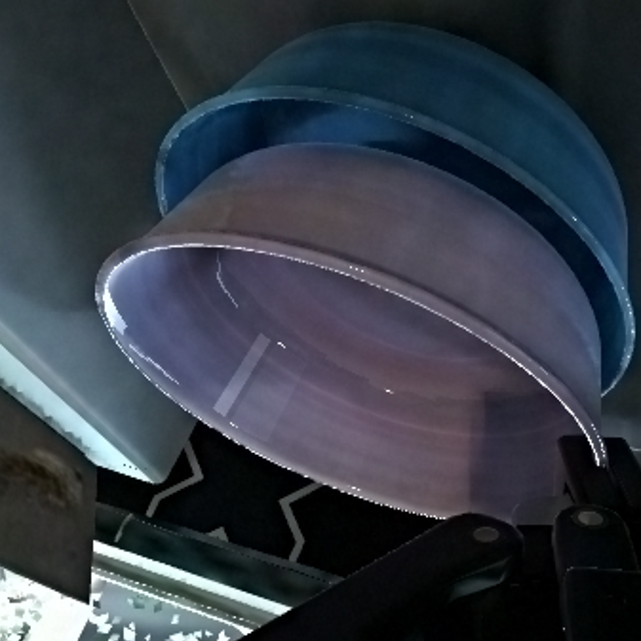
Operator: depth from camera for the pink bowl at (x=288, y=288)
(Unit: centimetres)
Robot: 20.9 cm.
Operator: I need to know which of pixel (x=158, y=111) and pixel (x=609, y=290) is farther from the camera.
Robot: Pixel (x=158, y=111).
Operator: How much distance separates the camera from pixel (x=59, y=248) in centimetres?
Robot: 32.1 cm.
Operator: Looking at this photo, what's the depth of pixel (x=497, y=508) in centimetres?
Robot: 19.1 cm.
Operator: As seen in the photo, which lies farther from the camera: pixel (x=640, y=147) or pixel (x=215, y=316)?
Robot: Pixel (x=215, y=316).
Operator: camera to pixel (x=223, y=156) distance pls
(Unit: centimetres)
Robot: 20.0 cm.
